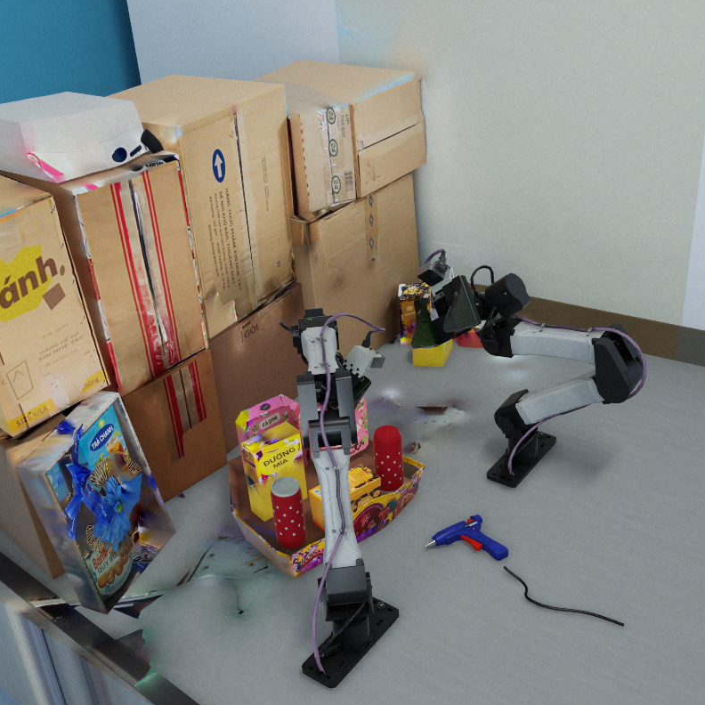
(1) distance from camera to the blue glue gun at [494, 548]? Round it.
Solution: roughly 1.8 m
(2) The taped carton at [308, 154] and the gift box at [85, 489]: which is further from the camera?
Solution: the taped carton
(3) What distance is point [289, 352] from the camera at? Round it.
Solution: roughly 2.2 m
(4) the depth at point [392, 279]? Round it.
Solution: roughly 2.5 m
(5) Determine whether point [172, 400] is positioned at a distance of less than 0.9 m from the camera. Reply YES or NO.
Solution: NO
